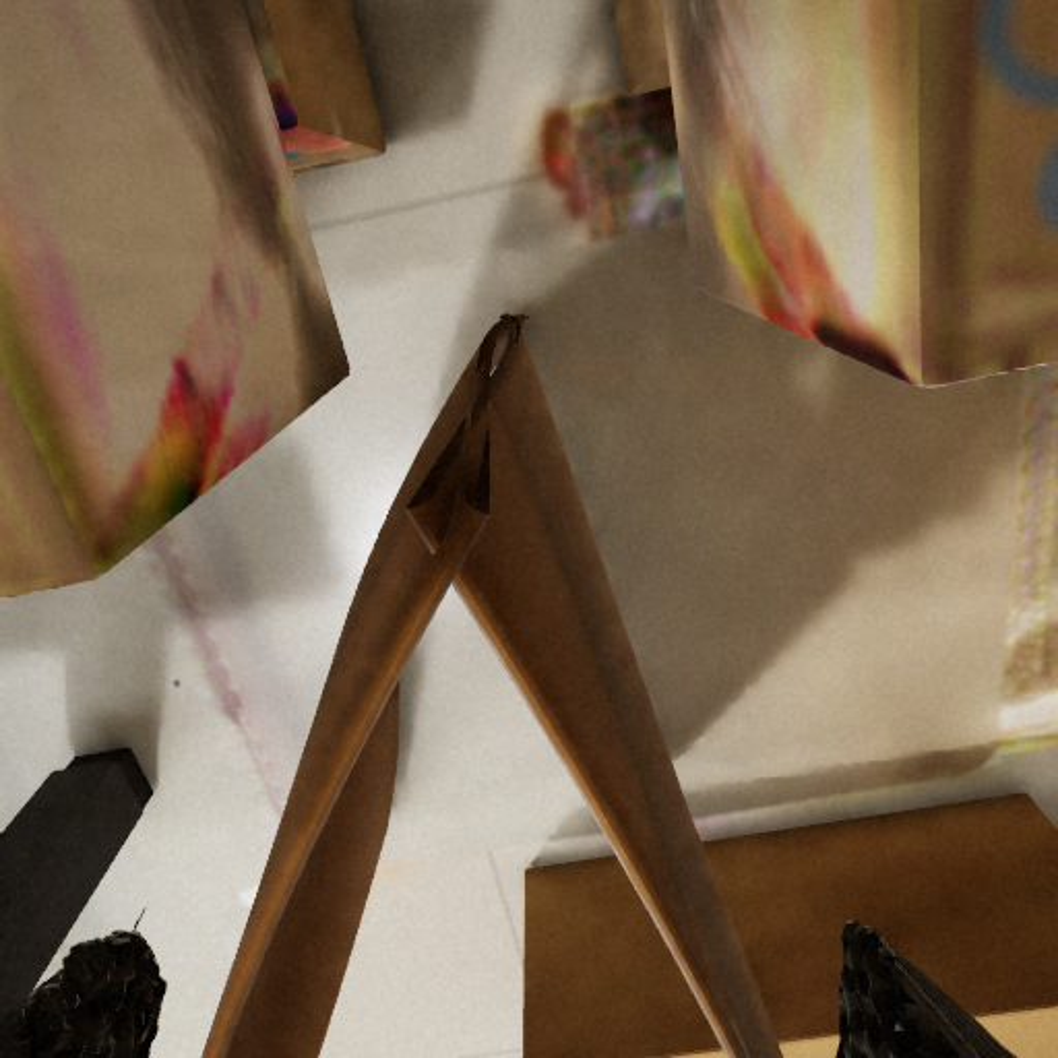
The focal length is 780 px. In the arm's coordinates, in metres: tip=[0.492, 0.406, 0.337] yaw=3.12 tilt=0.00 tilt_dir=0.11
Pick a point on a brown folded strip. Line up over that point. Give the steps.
Brown folded strip: at (538, 581)
Going straight down, the gripper lands at: (522, 385)
Gap right in the picture ≈ 0.007 m
Gap up in the picture ≈ 0.023 m, ignoring height (the point only appears below the landing spot because of the viewpoint)
Picture right, in the arm's axes = (cos(yaw), sin(yaw)) = (cos(3.12), sin(3.12)) = (-1.000, 0.022)
Picture up, in the arm's axes = (-sin(yaw), cos(yaw)) = (-0.022, -1.000)
Move = gap right × picture right + gap up × picture up = 0.007 × (-1.000, 0.022) + 0.023 × (-0.022, -1.000) = (-0.008, -0.023) m
New position = tip + move = (0.492, 0.406) + (-0.008, -0.023) = (0.484, 0.383) m
Distance to move = √((-0.008)² + (-0.023)²) = 0.024 m
Lined up to begin with (within 0.02 m)? 0.024 ≥ 0.02, so no
